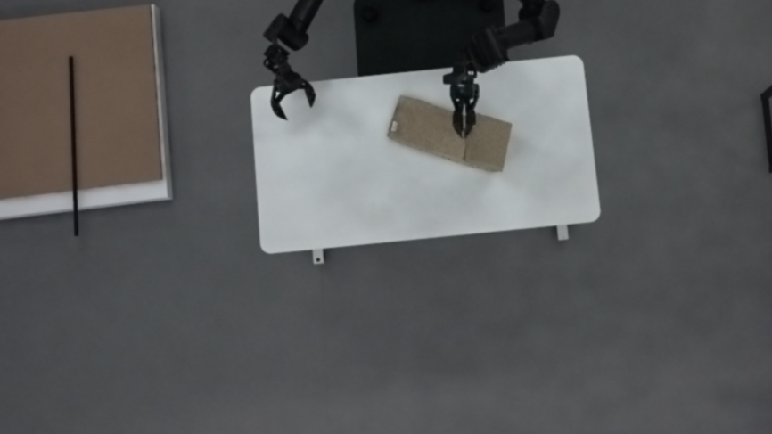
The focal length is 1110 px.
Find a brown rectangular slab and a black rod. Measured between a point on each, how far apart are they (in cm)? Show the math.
Brown rectangular slab: at (120, 102), depth ≈ 468.5 cm
Black rod: at (77, 221), depth ≈ 460.4 cm
Offset in the image plane ≈ 51.9 cm
Depth offset = 468.5 - 460.4 = 8.1 cm
Total distance = √(offset in the image plane² + depth offset²) = √(51.9² + 8.1²) = 52.5 cm
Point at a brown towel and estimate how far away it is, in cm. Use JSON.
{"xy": [442, 142], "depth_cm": 390.6}
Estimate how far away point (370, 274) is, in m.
4.65
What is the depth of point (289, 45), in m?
3.76
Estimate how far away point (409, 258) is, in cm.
465.0
